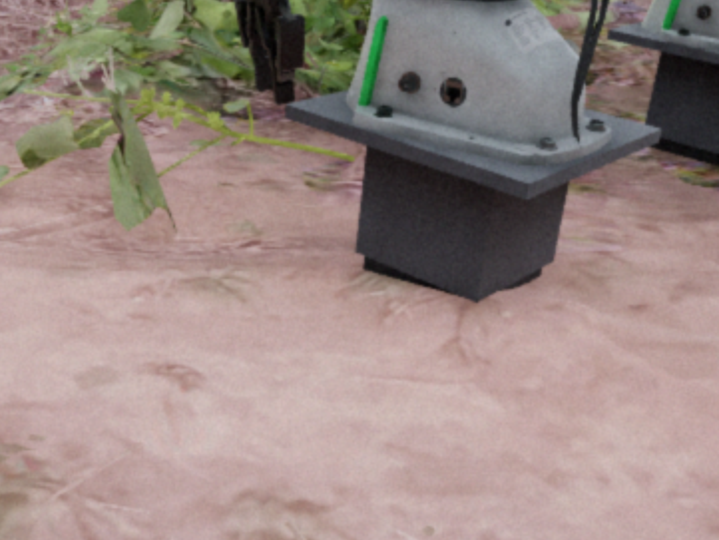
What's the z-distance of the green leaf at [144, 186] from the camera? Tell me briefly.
I'd say 96.4cm.
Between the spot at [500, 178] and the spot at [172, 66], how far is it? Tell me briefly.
It's about 76.1cm.
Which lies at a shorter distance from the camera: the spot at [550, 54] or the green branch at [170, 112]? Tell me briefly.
It's the spot at [550, 54].
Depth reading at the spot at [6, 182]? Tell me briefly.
Its depth is about 102.1cm.
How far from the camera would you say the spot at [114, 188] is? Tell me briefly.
Depth: 93.3cm.
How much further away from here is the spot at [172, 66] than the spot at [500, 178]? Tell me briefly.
63.9cm behind.
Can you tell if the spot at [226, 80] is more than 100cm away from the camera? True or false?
true
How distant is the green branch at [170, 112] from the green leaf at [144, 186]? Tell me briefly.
Roughly 15.9cm.
